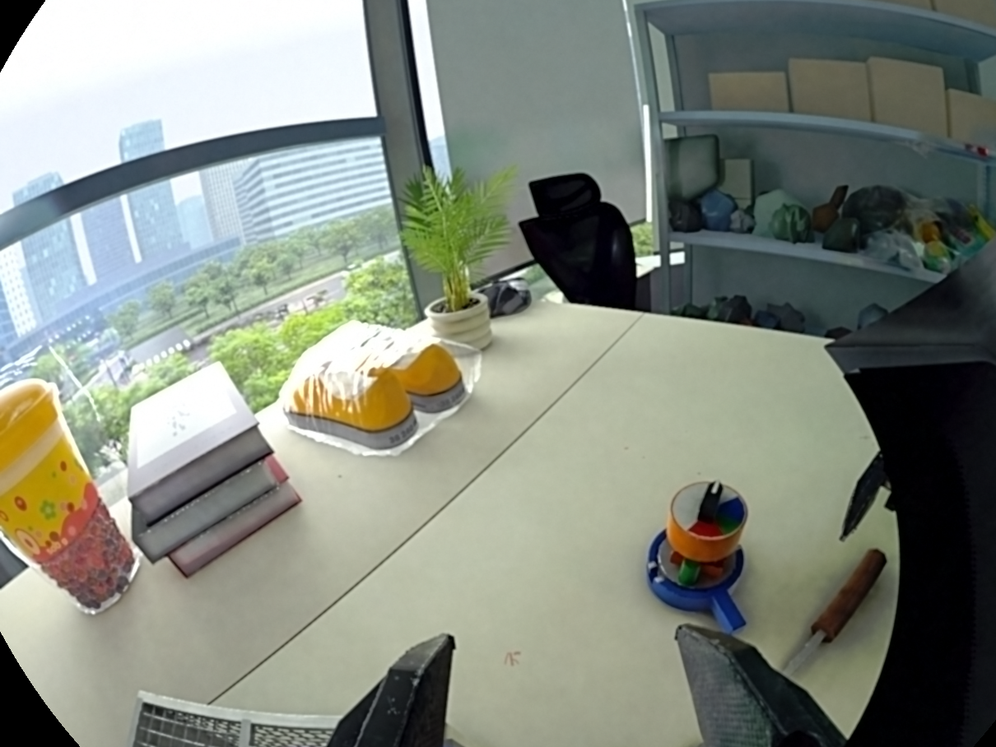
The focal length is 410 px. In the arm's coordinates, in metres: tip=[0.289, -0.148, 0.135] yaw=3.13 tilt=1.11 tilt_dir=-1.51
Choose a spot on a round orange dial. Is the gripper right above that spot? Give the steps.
Round orange dial: pixel (691, 525)
Where the gripper would land: (585, 739)
Gap right in the picture ≈ 0.074 m
Gap up in the picture ≈ 0.103 m
Picture right, in the arm's axes = (cos(yaw), sin(yaw)) = (cos(3.13), sin(3.13)) = (-1.000, 0.012)
Picture up, in the arm's axes = (-sin(yaw), cos(yaw)) = (-0.012, -1.000)
Move = gap right × picture right + gap up × picture up = 0.074 × (-1.000, 0.012) + 0.103 × (-0.012, -1.000) = (-0.075, -0.102) m
Target = tip + move = (0.289, -0.148) + (-0.075, -0.102) = (0.214, -0.250) m
Distance to move = √((-0.075)² + (-0.102)²) = 0.127 m
Lined up (within 0.02 m)? 0.127 ≥ 0.02, so no
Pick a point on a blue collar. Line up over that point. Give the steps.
Blue collar: pixel (719, 596)
Where the gripper would land: (585, 739)
Gap right in the picture ≈ 0.094 m
Gap up in the picture ≈ 0.076 m
Picture right, in the arm's axes = (cos(yaw), sin(yaw)) = (cos(3.13), sin(3.13)) = (-1.000, 0.012)
Picture up, in the arm's axes = (-sin(yaw), cos(yaw)) = (-0.012, -1.000)
Move = gap right × picture right + gap up × picture up = 0.094 × (-1.000, 0.012) + 0.076 × (-0.012, -1.000) = (-0.095, -0.075) m
Target = tip + move = (0.289, -0.148) + (-0.095, -0.075) = (0.194, -0.223) m
Distance to move = √((-0.095)² + (-0.075)²) = 0.121 m
Already lined up (within 0.02 m)? 0.121 ≥ 0.02, so no
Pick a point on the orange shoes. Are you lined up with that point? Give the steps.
Orange shoes: pixel (358, 412)
Where the gripper would land: (585, 739)
Gap right in the picture ≈ -0.216 m
Gap up in the picture ≈ 0.308 m
Picture right, in the arm's axes = (cos(yaw), sin(yaw)) = (cos(3.13), sin(3.13)) = (-1.000, 0.012)
Picture up, in the arm's axes = (-sin(yaw), cos(yaw)) = (-0.012, -1.000)
Move = gap right × picture right + gap up × picture up = -0.216 × (-1.000, 0.012) + 0.308 × (-0.012, -1.000) = (0.212, -0.311) m
Target = tip + move = (0.289, -0.148) + (0.212, -0.311) = (0.501, -0.459) m
Distance to move = √(0.212² + (-0.311)²) = 0.376 m
Lined up (within 0.02 m)? 0.376 ≥ 0.02, so no
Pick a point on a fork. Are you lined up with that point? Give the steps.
Fork: pixel (840, 605)
Where the gripper would land: (585, 739)
Gap right in the picture ≈ 0.175 m
Gap up in the picture ≈ 0.040 m
Picture right, in the arm's axes = (cos(yaw), sin(yaw)) = (cos(3.13), sin(3.13)) = (-1.000, 0.012)
Picture up, in the arm's axes = (-sin(yaw), cos(yaw)) = (-0.012, -1.000)
Move = gap right × picture right + gap up × picture up = 0.175 × (-1.000, 0.012) + 0.040 × (-0.012, -1.000) = (-0.175, -0.038) m
Target = tip + move = (0.289, -0.148) + (-0.175, -0.038) = (0.114, -0.186) m
Distance to move = √((-0.175)² + (-0.038)²) = 0.179 m
Lined up (within 0.02 m)? 0.179 ≥ 0.02, so no
